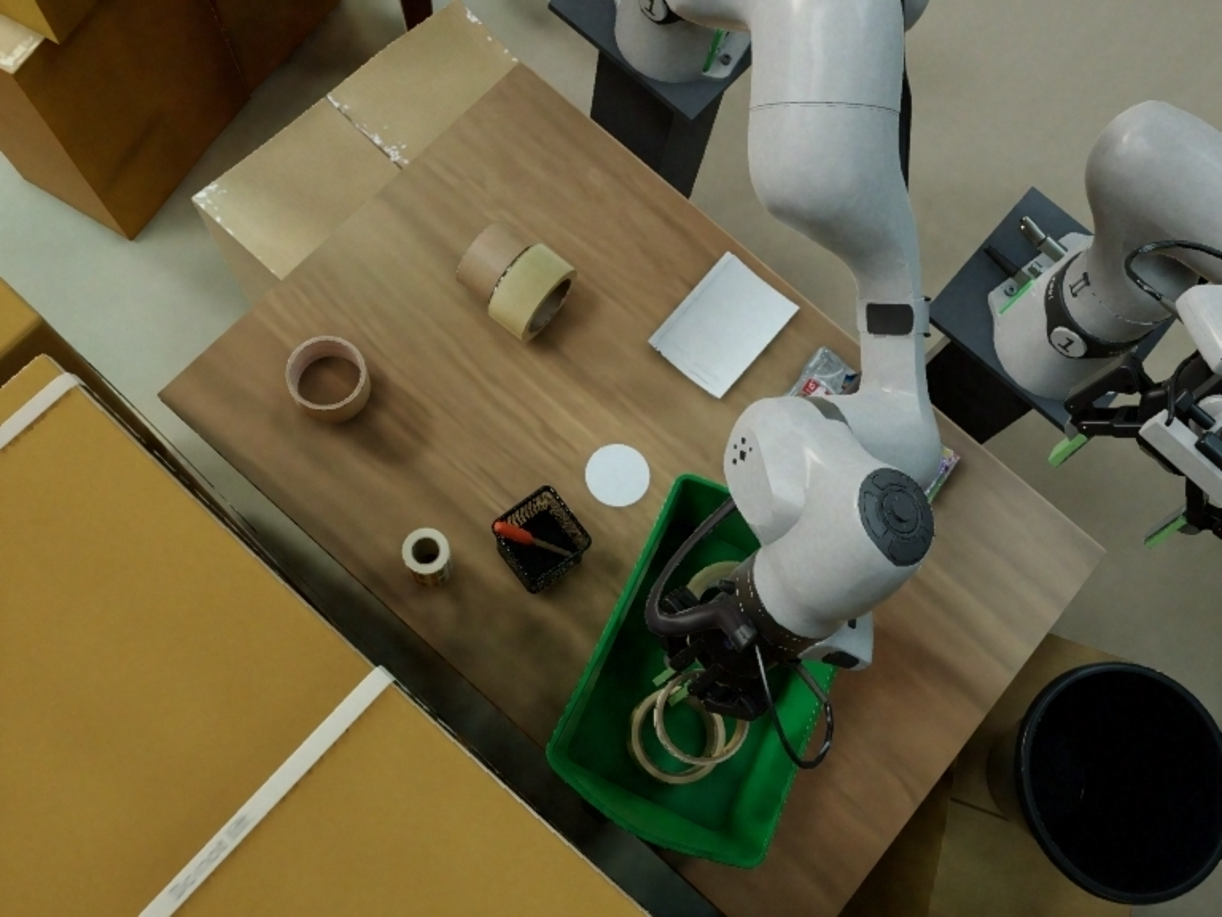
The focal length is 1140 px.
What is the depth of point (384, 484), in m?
1.268
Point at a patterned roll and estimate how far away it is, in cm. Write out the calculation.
Pixel: (428, 540)
Edges: (402, 558), (451, 558)
Apparent span = 451 − 402 = 49 px
True span ≈ 4.9 cm
Distance = focal length × true span / apparent span = 1140 × 4.9 / 49 = 114.0 cm
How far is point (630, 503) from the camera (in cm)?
128.8
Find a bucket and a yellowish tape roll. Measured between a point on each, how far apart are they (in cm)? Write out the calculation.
Bucket: pixel (1103, 817), depth ≈ 145.5 cm
Yellowish tape roll: pixel (544, 277), depth ≈ 124.6 cm
Offset across the image ≈ 95.7 cm
Depth offset = 145.5 − 124.6 = 20.9 cm
Distance = √(offset across the image² + depth offset²) = √(95.7² + 20.9²) = 98.0 cm
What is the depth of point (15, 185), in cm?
210.2
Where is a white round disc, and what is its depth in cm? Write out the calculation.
Pixel: (616, 479)
Edges: (585, 475), (648, 475)
Apparent span = 648 − 585 = 63 px
True span ≈ 7.2 cm
Distance = focal length × true span / apparent span = 1140 × 7.2 / 63 = 130.3 cm
